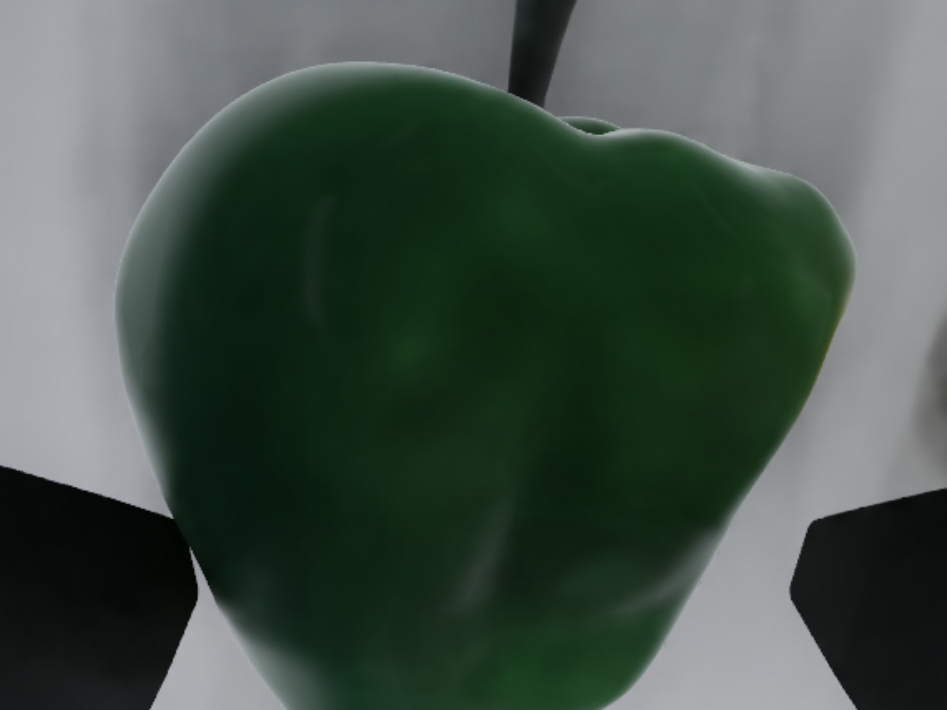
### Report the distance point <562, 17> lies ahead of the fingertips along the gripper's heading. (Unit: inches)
0.6 inches

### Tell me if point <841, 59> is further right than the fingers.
Yes

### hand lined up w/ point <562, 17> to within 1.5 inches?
No

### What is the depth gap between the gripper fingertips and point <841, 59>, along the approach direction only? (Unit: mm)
80 millimeters

